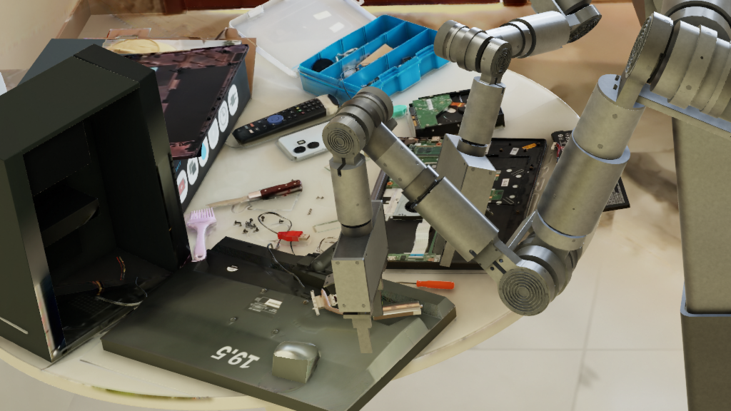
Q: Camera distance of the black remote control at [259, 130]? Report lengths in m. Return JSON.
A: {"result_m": 4.18}
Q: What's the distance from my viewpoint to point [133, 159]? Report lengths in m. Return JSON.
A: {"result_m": 3.78}
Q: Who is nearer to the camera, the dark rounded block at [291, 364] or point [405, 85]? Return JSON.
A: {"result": "dark rounded block at [291, 364]"}
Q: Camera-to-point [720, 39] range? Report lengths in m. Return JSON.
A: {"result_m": 3.22}
